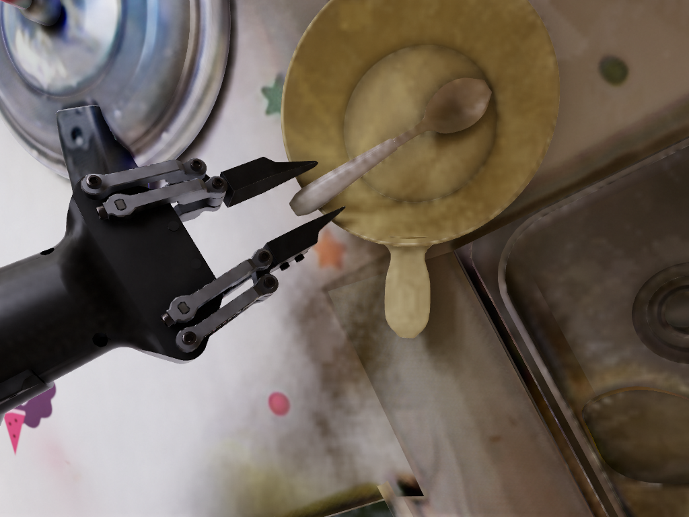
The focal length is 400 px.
Query: Not the pixel distance, the real one: how far is the spoon at pixel (463, 110) from the spot at (535, 242), in millimetres? Just the number.
Result: 261
Query: If I drew a straight line from the spot at (453, 212) to the spot at (585, 240), how long would it be, in millimetres? Just the number.
Result: 280
Query: Depth check: is the spoon at pixel (463, 110) in front of the spot at (535, 242) from the camera's point of view? Yes or no?
Result: Yes.
Query: camera to the spot at (453, 212) distance pls
I need it in millimetres. Just the number.
Result: 250
